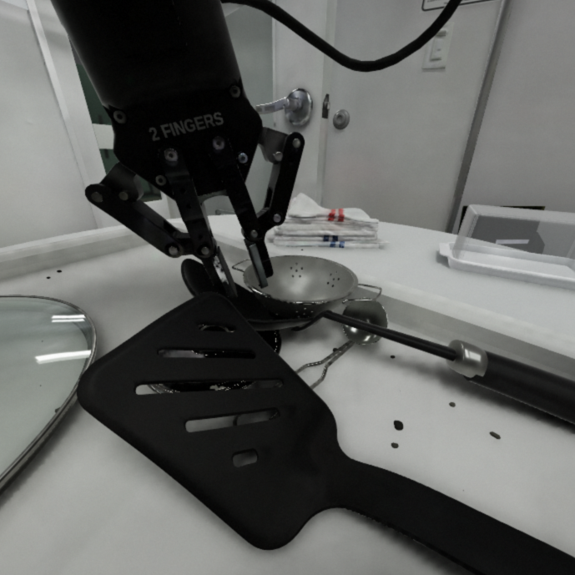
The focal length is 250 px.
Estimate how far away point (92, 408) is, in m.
0.097
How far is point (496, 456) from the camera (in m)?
0.123
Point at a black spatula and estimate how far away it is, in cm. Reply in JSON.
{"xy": [324, 478], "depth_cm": 10.9}
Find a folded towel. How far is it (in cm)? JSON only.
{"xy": [310, 215], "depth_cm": 38.9}
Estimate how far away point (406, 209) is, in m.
0.945
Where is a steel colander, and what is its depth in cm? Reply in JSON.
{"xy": [315, 275], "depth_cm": 25.6}
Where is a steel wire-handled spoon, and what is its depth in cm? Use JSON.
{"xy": [349, 330], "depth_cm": 20.2}
